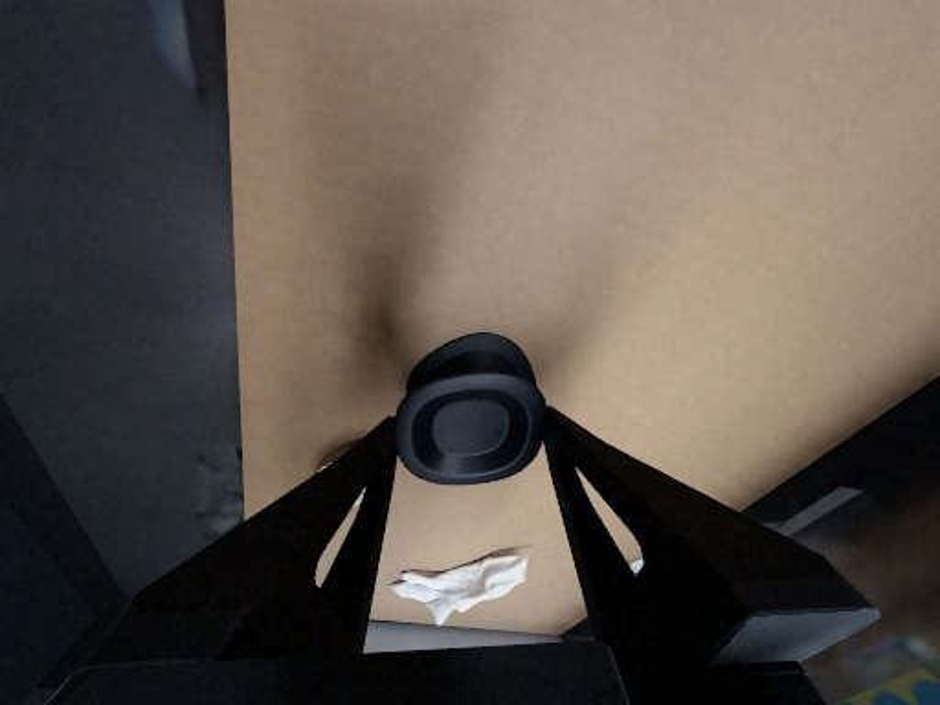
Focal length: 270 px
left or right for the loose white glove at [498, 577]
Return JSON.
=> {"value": "right"}
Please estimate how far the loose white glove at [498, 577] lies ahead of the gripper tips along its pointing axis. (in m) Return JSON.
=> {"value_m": 0.011}
